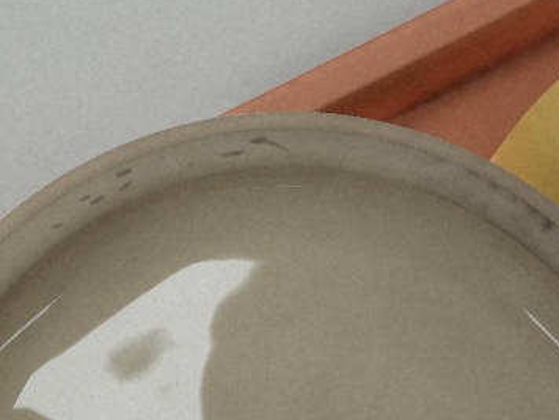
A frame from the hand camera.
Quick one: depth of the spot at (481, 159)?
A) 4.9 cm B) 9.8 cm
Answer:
B) 9.8 cm
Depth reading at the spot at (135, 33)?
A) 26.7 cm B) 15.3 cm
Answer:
A) 26.7 cm
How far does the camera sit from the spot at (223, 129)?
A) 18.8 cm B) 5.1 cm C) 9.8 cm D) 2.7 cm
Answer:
C) 9.8 cm
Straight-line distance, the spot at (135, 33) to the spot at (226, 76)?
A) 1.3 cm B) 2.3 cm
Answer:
B) 2.3 cm
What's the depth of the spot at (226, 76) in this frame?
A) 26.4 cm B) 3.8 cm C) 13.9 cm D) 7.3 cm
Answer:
A) 26.4 cm
